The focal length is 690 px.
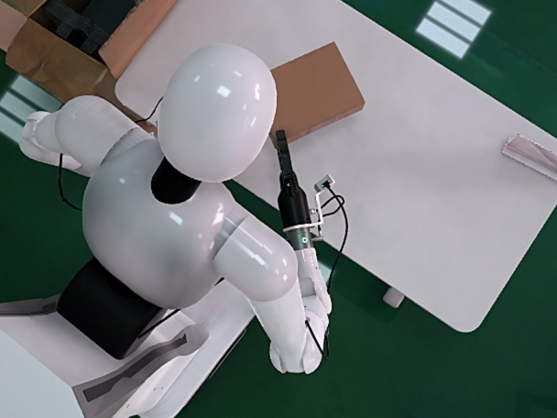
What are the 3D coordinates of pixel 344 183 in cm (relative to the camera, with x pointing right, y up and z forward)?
(18.0, 6.8, 186.9)

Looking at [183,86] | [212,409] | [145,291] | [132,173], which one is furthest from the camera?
[212,409]

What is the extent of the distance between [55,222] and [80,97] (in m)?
1.410

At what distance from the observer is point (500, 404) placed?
2453 millimetres

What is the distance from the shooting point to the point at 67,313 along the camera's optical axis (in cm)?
138.2

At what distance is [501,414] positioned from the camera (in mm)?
2448

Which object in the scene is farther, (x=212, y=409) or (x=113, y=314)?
(x=212, y=409)

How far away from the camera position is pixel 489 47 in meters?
2.648

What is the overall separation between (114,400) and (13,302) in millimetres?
278

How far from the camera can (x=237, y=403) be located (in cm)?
245.3

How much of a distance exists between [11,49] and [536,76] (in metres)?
1.873

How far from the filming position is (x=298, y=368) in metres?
1.421

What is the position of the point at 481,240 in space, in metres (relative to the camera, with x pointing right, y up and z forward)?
(0.544, -0.085, 1.846)

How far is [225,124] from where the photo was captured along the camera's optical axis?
3.319 feet

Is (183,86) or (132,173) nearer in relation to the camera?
(183,86)

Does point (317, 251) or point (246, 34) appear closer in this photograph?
point (246, 34)

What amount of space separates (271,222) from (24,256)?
92.1 centimetres

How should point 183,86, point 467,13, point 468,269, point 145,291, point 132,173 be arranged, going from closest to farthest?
point 183,86 → point 132,173 → point 145,291 → point 468,269 → point 467,13

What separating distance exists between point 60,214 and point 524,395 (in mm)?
1814

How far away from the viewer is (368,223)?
185.3 centimetres

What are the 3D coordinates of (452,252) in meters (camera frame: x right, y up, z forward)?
(0.464, -0.116, 1.841)

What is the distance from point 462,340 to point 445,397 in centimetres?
21.1

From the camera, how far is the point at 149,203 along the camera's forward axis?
1158 millimetres
